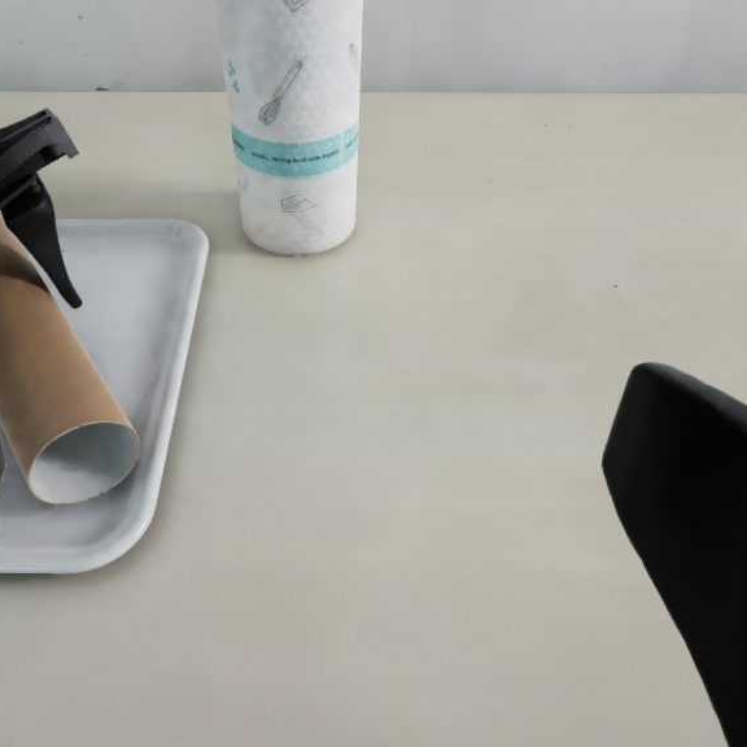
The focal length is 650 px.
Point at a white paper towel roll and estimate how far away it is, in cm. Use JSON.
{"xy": [315, 48], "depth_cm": 34.8}
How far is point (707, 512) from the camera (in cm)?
8.5
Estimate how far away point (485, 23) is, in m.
0.571
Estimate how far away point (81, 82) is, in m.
0.628
